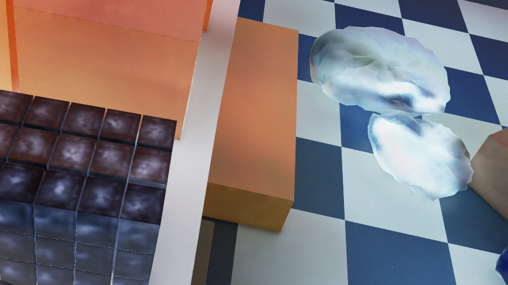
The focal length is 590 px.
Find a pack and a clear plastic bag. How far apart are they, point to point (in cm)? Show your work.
Pack: at (61, 229), depth ~ 53.7 cm
Clear plastic bag: at (347, 62), depth ~ 208.0 cm
Offset across the image ~ 71.6 cm
Depth offset = 208.0 - 53.7 = 154.3 cm
Total distance = sqrt(offset across the image**2 + depth offset**2) = sqrt(71.6**2 + 154.3**2) = 170.1 cm
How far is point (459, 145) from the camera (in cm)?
182.0
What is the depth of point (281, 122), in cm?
172.4
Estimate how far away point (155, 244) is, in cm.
54.2
